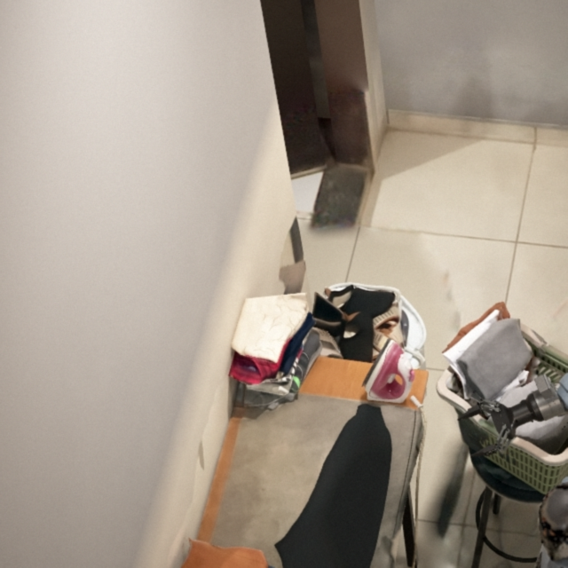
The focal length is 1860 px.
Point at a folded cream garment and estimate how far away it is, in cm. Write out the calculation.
Location: (272, 319)
Edges: (239, 313), (297, 331)
Apparent span = √((297 − 239)² + (331 − 313)²) = 61 px
True span ≈ 14.9 cm
Depth = focal length × true span ÷ apparent span = 1860 × 14.9 ÷ 61 = 454.3 cm
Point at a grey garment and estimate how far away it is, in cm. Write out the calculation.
Location: (483, 375)
Edges: (466, 387), (520, 333)
Apparent span = √((520 − 466)² + (387 − 333)²) = 76 px
True span ≈ 19.9 cm
Depth = focal length × true span ÷ apparent span = 1860 × 19.9 ÷ 76 = 487.0 cm
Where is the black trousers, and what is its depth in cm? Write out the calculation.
Location: (366, 457)
Edges: (317, 479), (382, 517)
Apparent span = √((382 − 317)² + (517 − 479)²) = 75 px
True span ≈ 18.5 cm
Depth = focal length × true span ÷ apparent span = 1860 × 18.5 ÷ 75 = 458.8 cm
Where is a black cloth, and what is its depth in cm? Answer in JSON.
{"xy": [359, 347], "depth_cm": 484.9}
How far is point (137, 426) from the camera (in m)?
3.820
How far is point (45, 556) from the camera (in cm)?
335.2
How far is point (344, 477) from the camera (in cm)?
445.6
